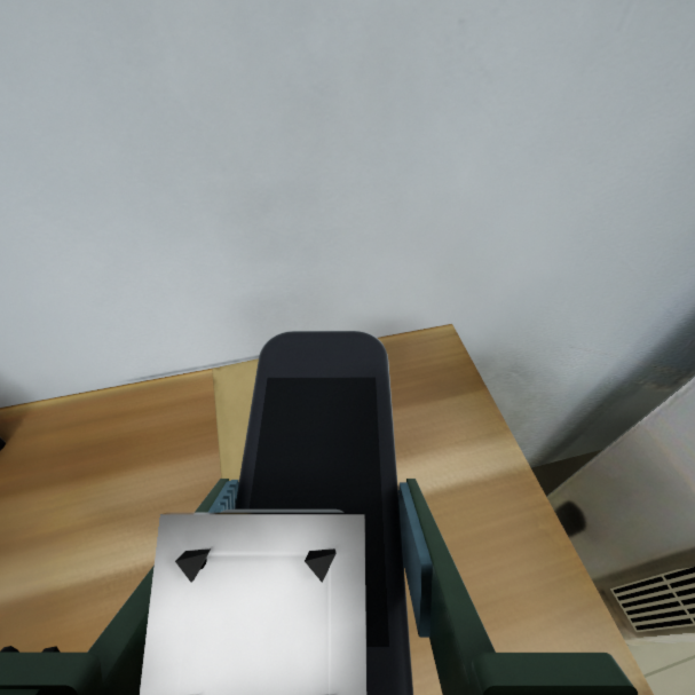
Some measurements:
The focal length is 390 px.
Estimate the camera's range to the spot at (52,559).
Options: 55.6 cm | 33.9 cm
33.9 cm
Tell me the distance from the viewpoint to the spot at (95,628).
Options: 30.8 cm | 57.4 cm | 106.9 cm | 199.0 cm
30.8 cm
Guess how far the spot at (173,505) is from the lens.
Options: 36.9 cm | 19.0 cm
36.9 cm
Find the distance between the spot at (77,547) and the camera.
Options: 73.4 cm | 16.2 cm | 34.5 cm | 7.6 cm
34.5 cm
